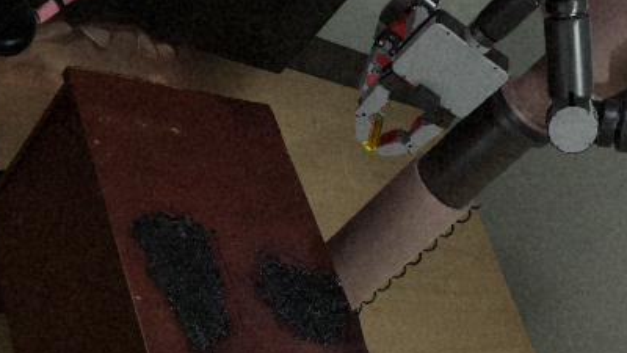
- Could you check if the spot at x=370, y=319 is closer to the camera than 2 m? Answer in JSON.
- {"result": false}
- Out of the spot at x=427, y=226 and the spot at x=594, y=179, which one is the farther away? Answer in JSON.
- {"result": "spot at x=594, y=179"}
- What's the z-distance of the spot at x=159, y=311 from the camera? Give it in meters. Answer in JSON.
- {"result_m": 1.51}
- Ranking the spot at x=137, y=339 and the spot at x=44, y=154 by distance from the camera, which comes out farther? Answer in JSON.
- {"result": "spot at x=44, y=154"}
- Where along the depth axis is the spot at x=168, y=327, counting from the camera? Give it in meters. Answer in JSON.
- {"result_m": 1.51}
